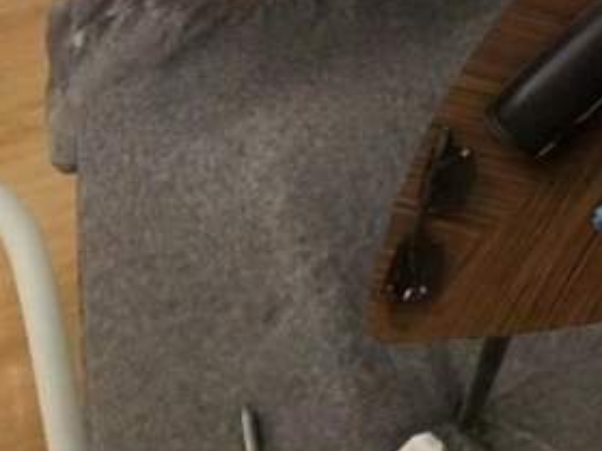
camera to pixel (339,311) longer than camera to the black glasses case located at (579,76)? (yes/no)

yes

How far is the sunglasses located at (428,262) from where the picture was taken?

roughly 1.35 m

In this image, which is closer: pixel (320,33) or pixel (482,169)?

pixel (482,169)

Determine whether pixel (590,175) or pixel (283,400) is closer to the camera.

pixel (590,175)

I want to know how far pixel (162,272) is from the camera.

roughly 1.90 m

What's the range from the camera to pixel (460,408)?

roughly 1.81 m

